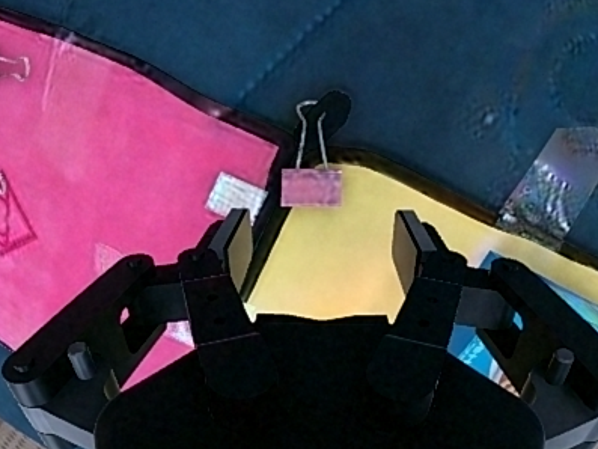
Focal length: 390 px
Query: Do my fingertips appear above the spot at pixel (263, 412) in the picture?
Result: Yes
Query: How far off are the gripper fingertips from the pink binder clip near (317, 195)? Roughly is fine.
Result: 0.05 m
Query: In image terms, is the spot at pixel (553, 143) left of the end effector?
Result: No
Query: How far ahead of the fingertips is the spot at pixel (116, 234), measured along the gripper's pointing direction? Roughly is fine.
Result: 0.06 m
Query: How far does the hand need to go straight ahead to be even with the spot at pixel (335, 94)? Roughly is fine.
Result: 0.06 m
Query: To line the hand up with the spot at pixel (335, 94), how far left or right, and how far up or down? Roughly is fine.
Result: Right 0.01 m and up 0.05 m
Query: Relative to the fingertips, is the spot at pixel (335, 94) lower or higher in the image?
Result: Higher
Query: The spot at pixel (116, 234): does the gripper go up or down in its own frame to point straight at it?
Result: Down
